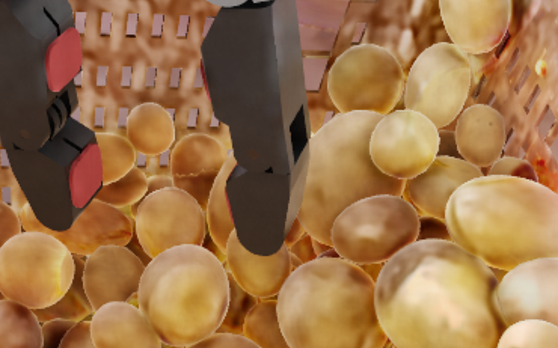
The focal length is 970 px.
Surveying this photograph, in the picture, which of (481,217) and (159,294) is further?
(159,294)

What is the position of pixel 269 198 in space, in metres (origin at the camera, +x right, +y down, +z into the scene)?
(-0.005, 0.012, 0.492)

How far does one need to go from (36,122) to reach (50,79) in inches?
1.10

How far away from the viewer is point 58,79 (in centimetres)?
50.1

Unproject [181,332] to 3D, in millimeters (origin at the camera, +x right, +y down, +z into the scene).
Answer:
(-54, 88, 538)

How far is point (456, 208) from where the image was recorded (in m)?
0.51

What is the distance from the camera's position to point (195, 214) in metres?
0.62

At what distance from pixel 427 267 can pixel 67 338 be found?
0.756 feet

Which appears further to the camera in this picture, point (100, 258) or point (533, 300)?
point (100, 258)

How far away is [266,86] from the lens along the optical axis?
0.45m

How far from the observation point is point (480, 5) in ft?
1.88

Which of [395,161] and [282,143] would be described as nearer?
[282,143]

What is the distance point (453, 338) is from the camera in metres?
0.47

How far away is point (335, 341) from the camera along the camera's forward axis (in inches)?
20.92

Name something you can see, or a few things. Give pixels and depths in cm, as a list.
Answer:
- potato [190,274]: 54.9 cm

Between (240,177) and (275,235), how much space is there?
38 mm

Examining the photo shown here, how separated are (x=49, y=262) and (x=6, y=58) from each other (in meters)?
0.15

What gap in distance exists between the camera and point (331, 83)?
0.63 metres
